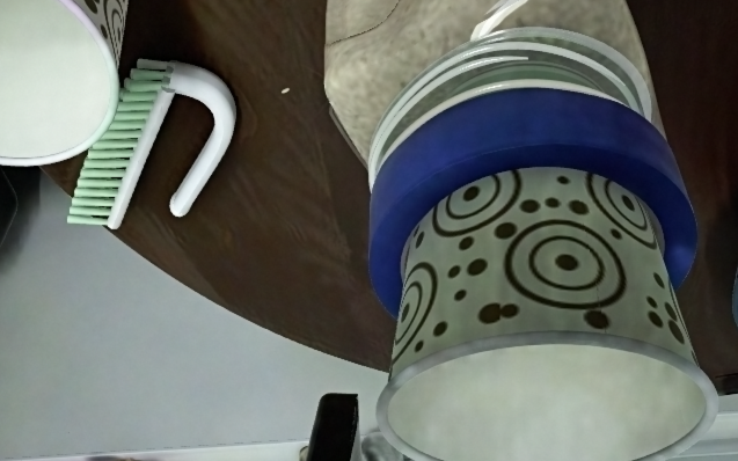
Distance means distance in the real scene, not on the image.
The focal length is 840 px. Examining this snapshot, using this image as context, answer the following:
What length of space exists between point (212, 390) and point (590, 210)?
3.311 ft

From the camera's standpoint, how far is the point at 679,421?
22.6 centimetres

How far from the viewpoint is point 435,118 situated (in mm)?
239

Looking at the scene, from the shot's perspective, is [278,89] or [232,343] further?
[232,343]

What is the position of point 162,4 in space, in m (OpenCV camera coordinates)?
(-0.095, -0.104, 0.389)

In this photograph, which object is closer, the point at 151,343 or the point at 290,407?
the point at 290,407

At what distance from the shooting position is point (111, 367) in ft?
3.978

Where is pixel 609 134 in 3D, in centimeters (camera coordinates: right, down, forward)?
(6.4, -2.6, 22.3)

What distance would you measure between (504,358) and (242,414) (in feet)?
2.970

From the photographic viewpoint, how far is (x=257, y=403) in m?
1.133

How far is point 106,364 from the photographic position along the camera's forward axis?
1218 mm

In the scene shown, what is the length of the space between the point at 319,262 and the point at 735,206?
0.811 ft

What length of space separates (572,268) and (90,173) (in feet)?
0.996

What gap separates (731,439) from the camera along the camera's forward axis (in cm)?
105.8

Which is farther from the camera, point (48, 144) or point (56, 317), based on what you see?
point (56, 317)

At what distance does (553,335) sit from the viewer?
0.182m

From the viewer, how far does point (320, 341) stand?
0.580 meters
